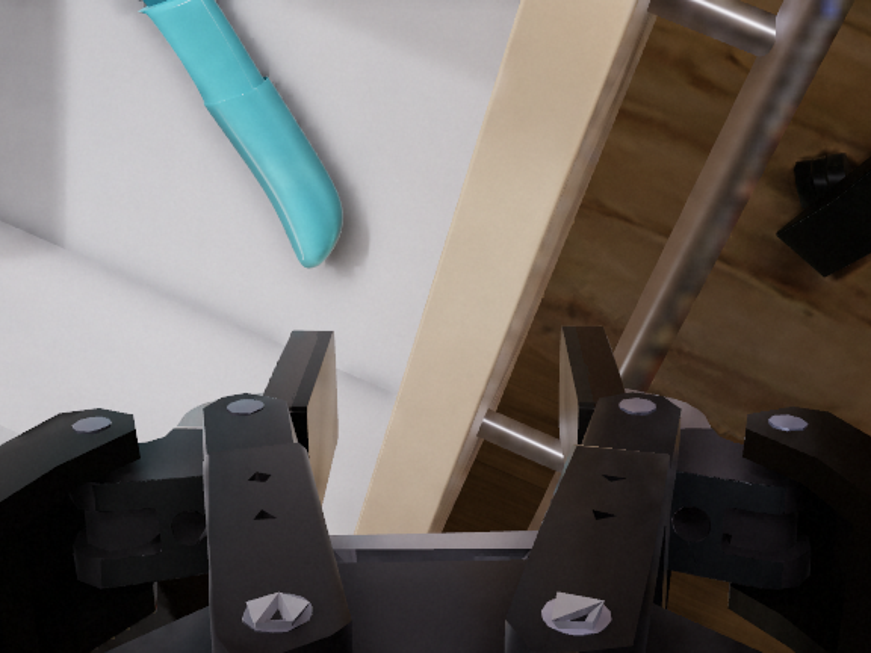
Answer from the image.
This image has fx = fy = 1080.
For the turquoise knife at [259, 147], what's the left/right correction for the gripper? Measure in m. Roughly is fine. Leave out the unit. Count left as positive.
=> +0.06
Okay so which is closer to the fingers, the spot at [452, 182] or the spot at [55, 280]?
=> spot at [452, 182]
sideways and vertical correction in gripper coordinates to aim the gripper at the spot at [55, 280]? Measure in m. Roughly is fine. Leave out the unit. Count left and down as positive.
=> +0.14, +0.03
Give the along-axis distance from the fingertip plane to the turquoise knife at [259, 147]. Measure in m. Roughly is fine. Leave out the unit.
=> 0.13
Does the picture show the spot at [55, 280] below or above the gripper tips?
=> above
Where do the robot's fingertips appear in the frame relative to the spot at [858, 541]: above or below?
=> above
